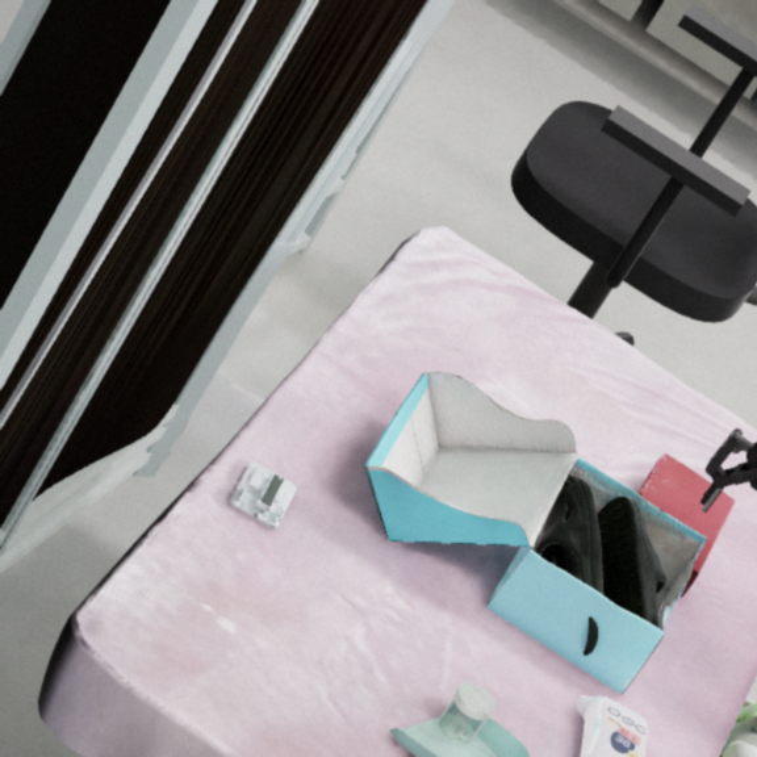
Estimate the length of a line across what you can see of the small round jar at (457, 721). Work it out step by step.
Real span: about 4.5 cm
Opposite edges: (443, 712), (476, 734)
Apparent span = sqrt((476 - 443)^2 + (734 - 712)^2) = 40 px
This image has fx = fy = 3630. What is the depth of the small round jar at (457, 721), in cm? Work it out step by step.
Depth = focal length * real span / apparent span = 3630 * 4.5 / 40 = 408.4 cm
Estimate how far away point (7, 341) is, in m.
3.391
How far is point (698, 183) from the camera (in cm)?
587.8
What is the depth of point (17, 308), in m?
3.380
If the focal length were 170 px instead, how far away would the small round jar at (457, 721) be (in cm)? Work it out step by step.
Depth = focal length * real span / apparent span = 170 * 4.5 / 40 = 19.1 cm
